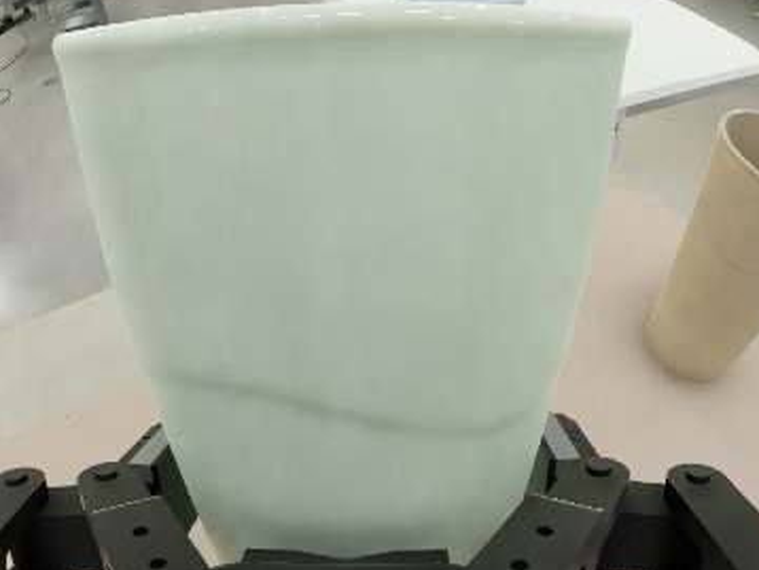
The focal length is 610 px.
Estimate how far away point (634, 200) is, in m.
0.478
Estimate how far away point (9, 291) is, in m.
1.635
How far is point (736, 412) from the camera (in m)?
0.340
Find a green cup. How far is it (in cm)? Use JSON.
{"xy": [259, 255], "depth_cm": 6.3}
